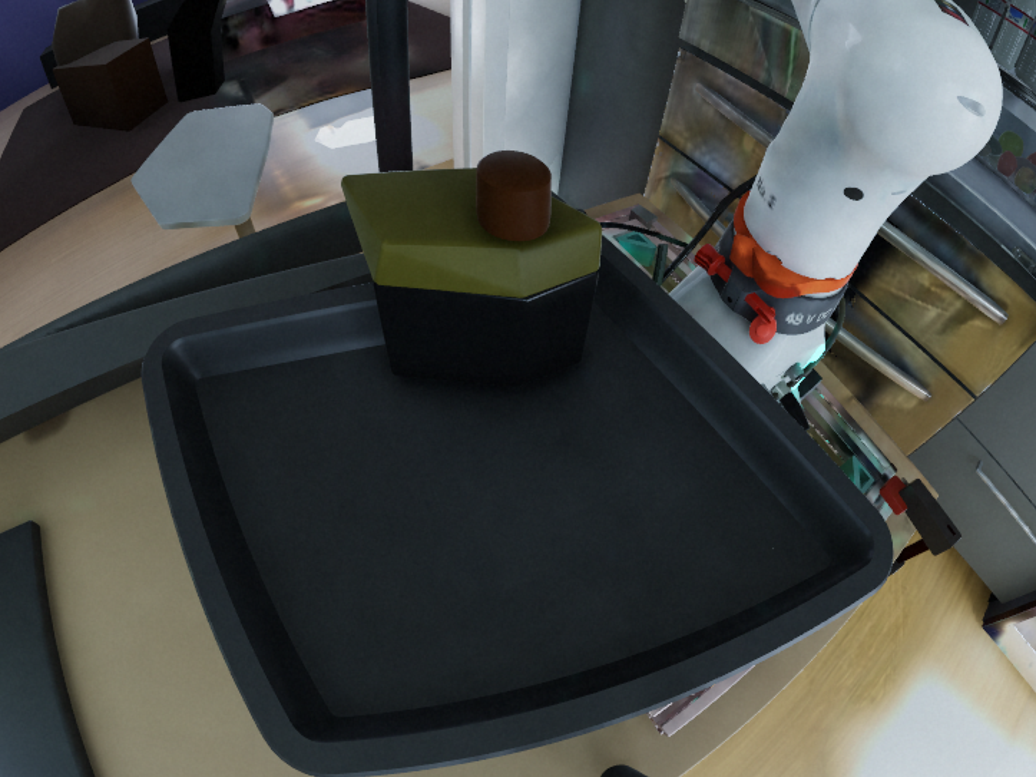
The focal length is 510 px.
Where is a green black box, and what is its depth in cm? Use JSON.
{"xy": [439, 271], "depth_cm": 25.7}
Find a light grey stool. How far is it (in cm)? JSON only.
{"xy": [188, 165], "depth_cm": 92.9}
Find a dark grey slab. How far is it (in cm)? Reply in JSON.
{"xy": [17, 578], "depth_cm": 28.9}
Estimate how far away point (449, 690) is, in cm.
21.1
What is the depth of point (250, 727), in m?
0.281
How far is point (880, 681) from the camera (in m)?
0.826
